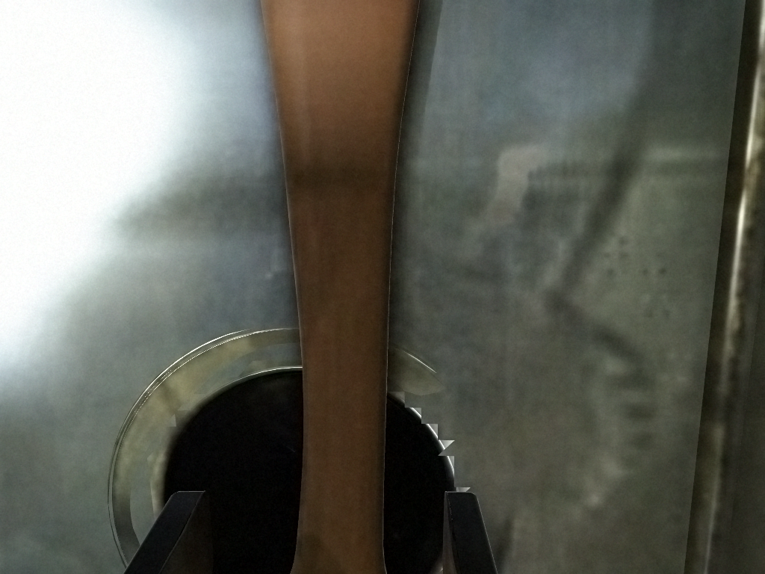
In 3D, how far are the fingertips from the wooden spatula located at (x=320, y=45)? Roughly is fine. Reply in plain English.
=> Something like 11 cm.
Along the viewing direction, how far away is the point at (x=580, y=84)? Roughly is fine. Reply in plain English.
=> Roughly 13 cm.
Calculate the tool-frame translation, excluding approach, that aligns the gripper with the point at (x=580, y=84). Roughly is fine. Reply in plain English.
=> You'd move 6 cm right and 10 cm up.
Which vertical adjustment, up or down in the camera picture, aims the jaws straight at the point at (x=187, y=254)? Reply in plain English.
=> In the picture, up.
